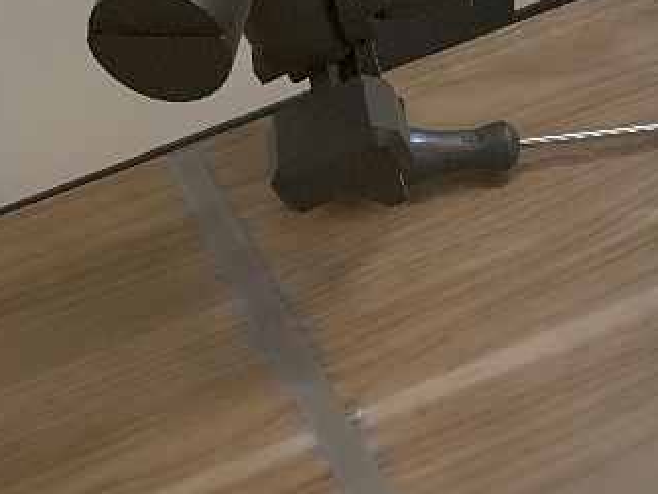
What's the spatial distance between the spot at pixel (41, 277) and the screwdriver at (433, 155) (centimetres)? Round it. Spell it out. Twenty-two centimetres
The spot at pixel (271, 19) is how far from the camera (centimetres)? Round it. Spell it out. Fifty centimetres
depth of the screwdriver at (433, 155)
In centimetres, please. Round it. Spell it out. Sixty centimetres
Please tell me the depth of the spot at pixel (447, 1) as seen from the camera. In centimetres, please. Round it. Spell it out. Fifty-one centimetres
